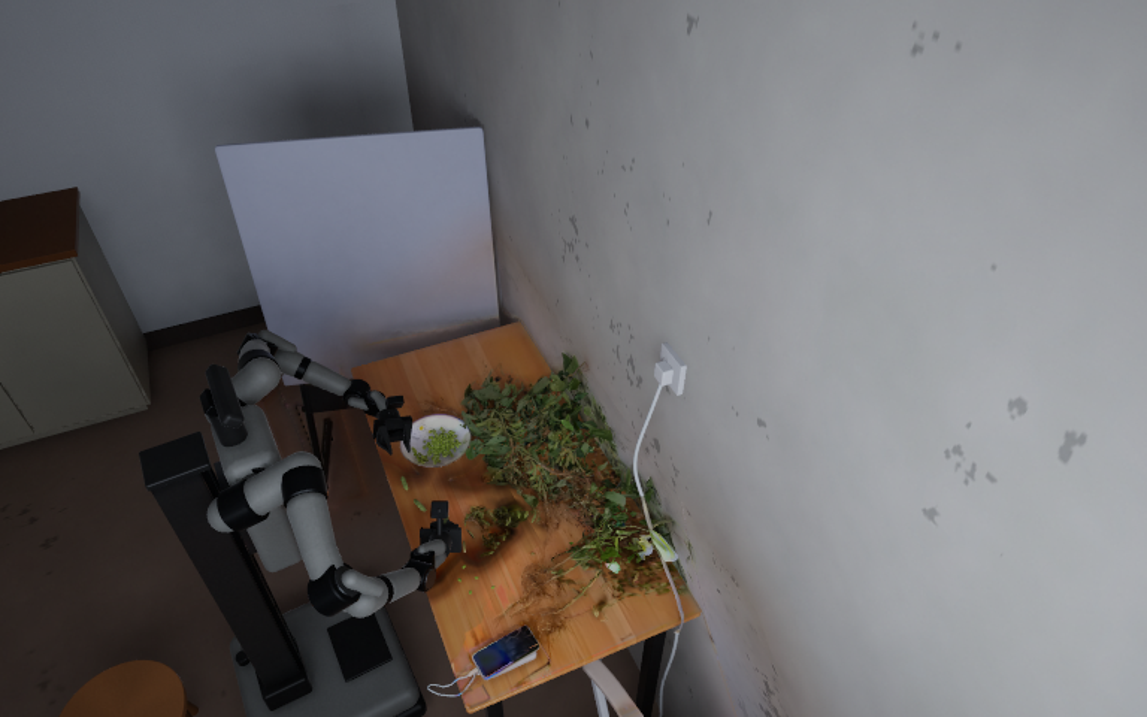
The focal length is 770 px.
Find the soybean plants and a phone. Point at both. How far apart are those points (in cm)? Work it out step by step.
Soybean plants: pixel (583, 556), depth ≈ 193.2 cm
Phone: pixel (502, 653), depth ≈ 179.3 cm
Gap in the image plane ≈ 26.7 cm
Depth gap = 193.2 - 179.3 = 13.9 cm
Straight-line distance = √(gap in the image plane² + depth gap²) = √(26.7² + 13.9²) = 30.1 cm
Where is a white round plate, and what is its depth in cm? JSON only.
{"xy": [447, 421], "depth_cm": 233.5}
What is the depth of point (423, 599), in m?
2.749
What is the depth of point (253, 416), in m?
1.740
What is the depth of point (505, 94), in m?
2.211
